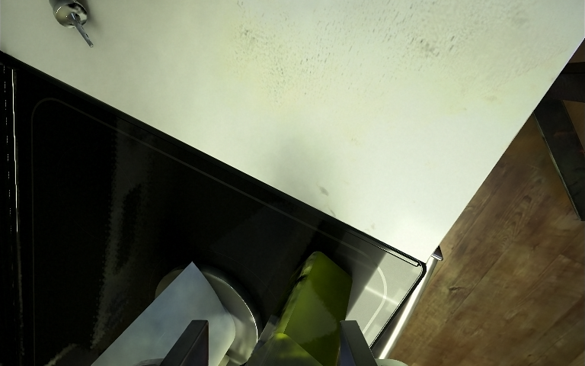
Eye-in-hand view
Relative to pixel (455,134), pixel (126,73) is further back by 0.089 m.
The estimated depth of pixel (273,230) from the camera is 0.353 m.
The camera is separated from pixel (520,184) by 1.057 m.
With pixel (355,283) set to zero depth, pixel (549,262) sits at 0.762 m.
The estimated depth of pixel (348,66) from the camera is 0.272 m.
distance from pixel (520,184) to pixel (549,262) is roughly 0.329 m
